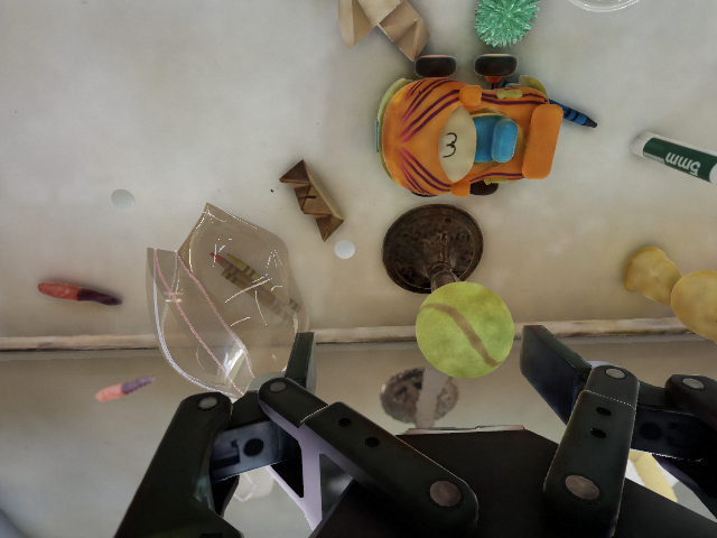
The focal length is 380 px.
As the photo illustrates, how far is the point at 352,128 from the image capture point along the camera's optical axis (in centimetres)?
30.4

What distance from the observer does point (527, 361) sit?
155 millimetres

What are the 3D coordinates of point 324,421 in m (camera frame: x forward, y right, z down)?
(0.089, -0.008, 0.035)

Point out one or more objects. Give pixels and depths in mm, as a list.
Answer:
- yellow bunny toy (683, 293): 302 mm
- tennis ball (476, 335): 229 mm
- green pom pom ball (509, 22): 242 mm
- dark candle stand (410, 251): 344 mm
- orange toy car (484, 149): 270 mm
- clear plastic bag (201, 324): 261 mm

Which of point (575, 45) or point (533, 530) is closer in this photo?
point (533, 530)

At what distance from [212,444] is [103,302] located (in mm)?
349

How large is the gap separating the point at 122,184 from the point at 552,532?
0.36 metres

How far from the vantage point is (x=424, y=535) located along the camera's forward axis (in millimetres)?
67

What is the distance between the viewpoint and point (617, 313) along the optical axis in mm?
403

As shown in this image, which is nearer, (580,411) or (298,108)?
(580,411)

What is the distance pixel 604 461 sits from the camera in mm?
76

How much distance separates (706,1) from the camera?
0.27 m

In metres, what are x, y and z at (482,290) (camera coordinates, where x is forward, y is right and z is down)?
(0.246, 0.079, 0.014)

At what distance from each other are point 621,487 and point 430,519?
0.121 ft

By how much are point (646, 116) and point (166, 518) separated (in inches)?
15.29

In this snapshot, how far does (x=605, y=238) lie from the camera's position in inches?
14.09

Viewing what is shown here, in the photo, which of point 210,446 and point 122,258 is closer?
point 210,446

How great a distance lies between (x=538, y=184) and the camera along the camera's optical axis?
0.33m
